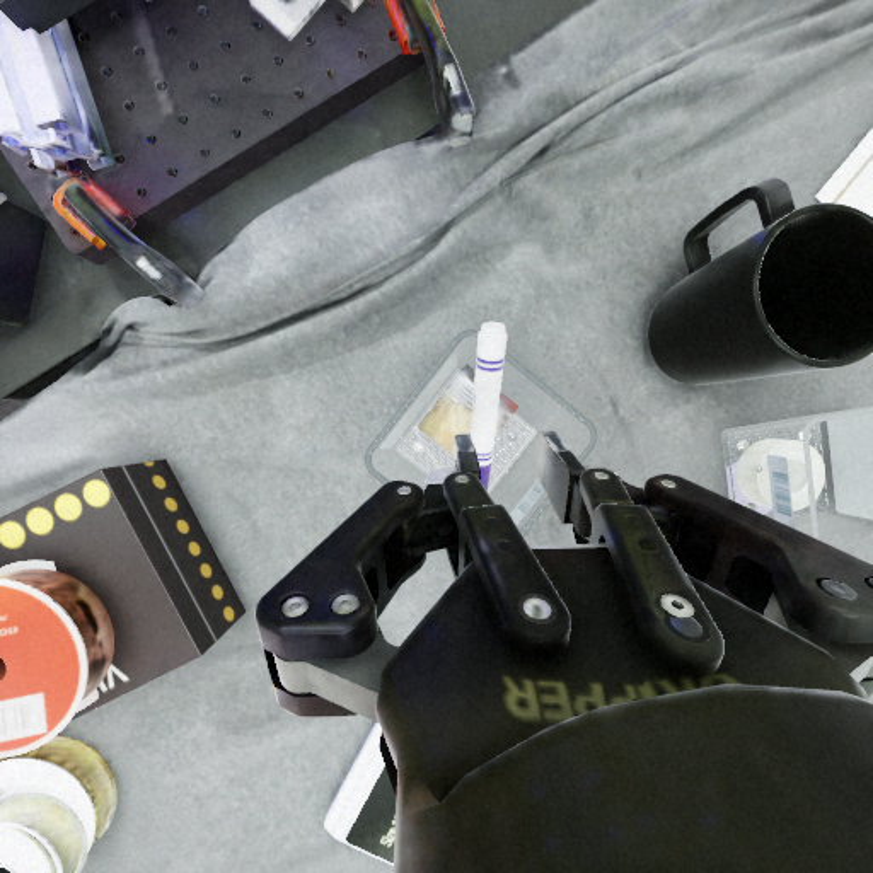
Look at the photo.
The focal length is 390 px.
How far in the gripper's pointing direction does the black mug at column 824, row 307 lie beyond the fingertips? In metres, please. 0.089 metres
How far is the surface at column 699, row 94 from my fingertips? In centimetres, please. 33.4 centimetres
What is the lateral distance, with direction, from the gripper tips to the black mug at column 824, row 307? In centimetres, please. right: 20.6 centimetres
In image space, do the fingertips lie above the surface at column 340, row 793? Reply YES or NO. YES
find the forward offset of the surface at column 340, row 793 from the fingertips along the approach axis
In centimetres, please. 1.3 centimetres
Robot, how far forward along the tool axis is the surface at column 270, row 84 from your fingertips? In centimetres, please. 19.0 centimetres
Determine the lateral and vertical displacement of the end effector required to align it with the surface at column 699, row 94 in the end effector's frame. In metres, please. right: 0.171 metres, up: 0.195 metres
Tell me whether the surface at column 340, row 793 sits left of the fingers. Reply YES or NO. YES
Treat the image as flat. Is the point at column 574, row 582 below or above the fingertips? below
